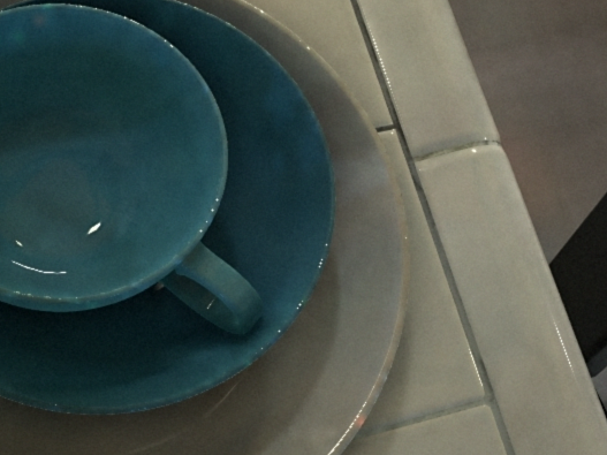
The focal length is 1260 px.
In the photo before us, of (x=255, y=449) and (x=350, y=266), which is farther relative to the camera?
(x=350, y=266)

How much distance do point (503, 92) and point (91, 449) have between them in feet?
4.018

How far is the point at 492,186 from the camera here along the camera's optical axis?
47.5 centimetres

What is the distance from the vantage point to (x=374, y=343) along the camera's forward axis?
1.364 ft

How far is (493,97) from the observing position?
1.565 meters

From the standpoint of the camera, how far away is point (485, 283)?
1.509 feet

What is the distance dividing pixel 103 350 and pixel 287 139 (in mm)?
93

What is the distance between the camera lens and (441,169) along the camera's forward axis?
1.562ft

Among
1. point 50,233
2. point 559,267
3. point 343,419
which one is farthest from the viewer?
point 559,267

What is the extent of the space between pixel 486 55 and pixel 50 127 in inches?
47.51

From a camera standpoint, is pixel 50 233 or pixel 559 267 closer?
pixel 50 233

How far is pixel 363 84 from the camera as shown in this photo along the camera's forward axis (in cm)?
48.8

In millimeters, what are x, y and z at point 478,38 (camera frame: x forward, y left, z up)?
(1596, -223, 241)

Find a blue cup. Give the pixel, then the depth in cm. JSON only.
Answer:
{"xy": [40, 153], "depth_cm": 43.8}

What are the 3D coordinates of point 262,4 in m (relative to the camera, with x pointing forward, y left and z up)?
(0.496, 0.016, 0.088)

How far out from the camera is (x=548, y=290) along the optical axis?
0.463 m

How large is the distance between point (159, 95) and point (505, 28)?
1.238 m

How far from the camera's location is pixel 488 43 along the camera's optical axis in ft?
5.235
